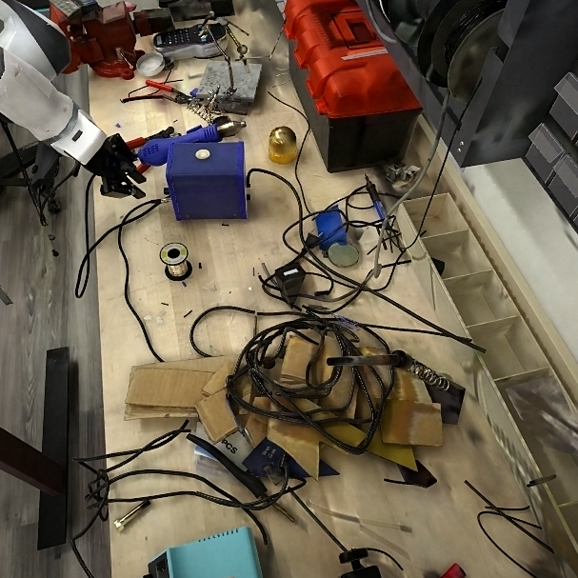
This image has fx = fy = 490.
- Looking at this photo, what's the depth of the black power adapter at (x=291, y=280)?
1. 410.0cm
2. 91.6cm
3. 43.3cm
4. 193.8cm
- 2. 91.6cm
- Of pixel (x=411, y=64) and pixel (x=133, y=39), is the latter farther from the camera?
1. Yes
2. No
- 1. Yes
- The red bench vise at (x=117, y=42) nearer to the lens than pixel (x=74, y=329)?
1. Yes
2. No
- 1. Yes
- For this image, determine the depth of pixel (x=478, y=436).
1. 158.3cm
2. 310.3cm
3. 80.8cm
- 3. 80.8cm
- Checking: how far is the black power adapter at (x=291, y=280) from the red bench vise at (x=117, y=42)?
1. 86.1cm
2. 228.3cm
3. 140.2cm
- 1. 86.1cm
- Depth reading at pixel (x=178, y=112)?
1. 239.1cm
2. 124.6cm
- 2. 124.6cm
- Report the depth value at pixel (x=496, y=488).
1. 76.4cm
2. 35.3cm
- 1. 76.4cm
